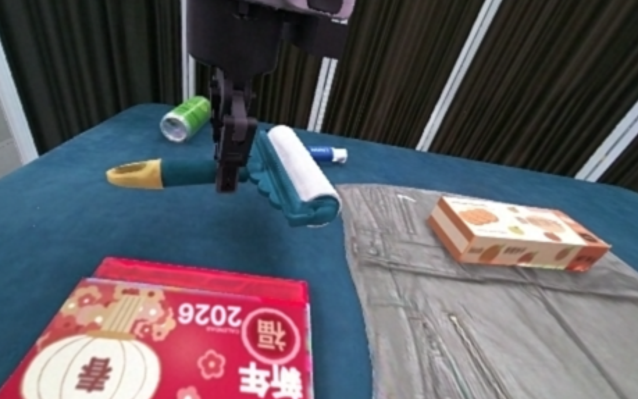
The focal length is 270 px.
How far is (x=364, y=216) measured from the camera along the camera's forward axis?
0.440m

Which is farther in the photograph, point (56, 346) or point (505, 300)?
point (505, 300)

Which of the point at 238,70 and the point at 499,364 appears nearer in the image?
the point at 238,70

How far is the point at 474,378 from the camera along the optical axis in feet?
0.882

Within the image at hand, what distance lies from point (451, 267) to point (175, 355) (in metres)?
0.341

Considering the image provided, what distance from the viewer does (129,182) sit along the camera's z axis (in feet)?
0.791

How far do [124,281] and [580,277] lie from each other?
60.1cm

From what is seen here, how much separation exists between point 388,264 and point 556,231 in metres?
0.271

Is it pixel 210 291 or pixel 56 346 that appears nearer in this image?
pixel 56 346

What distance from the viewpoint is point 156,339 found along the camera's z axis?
0.213 metres

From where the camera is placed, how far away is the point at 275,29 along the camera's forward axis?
20.3 centimetres

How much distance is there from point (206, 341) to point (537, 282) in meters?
0.426

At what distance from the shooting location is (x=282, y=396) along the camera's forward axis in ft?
0.684

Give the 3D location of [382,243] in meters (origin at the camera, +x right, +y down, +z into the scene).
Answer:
(0.085, 0.060, 0.394)

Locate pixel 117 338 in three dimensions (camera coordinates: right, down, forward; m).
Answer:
(-0.162, 0.110, 0.206)

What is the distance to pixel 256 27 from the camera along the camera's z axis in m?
0.189

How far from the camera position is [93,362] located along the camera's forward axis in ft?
0.623
